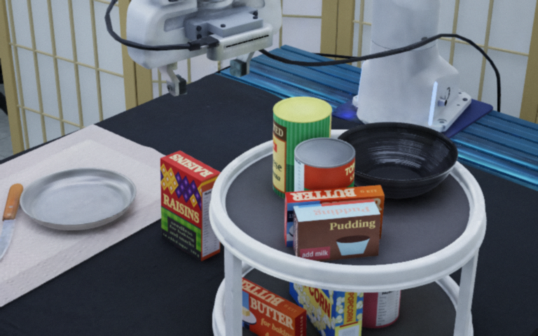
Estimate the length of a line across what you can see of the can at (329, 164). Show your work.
True size ≈ 6.2 cm
Edges: (294, 164), (354, 164)
Size in the image = 354 - 294 = 60 px
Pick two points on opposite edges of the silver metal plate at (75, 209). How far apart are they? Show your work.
True size ≈ 16.3 cm
Edges: (19, 198), (134, 198)
Size in the image = 134 - 19 = 115 px
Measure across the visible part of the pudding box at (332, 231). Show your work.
True size ≈ 8.6 cm
Edges: (293, 235), (379, 227)
Size in the image = sqrt((379 - 293)^2 + (235 - 227)^2) = 86 px
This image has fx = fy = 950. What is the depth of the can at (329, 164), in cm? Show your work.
Depth = focal length * true size / size in the image = 950 * 6.2 / 60 = 98.2 cm
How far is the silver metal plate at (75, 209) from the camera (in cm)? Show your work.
Depth = focal length * true size / size in the image = 950 * 16.3 / 115 = 134.7 cm
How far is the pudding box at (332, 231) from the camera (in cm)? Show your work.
Depth = focal length * true size / size in the image = 950 * 8.6 / 86 = 95.0 cm
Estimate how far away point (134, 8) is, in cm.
104.1
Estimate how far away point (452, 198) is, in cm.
105.5
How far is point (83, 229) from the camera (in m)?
1.307
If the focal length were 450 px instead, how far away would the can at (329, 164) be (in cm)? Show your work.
Depth = focal length * true size / size in the image = 450 * 6.2 / 60 = 46.5 cm
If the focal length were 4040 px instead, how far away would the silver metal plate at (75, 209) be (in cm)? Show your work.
Depth = focal length * true size / size in the image = 4040 * 16.3 / 115 = 572.6 cm
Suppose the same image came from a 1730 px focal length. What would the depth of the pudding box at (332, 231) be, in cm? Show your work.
Depth = focal length * true size / size in the image = 1730 * 8.6 / 86 = 173.0 cm
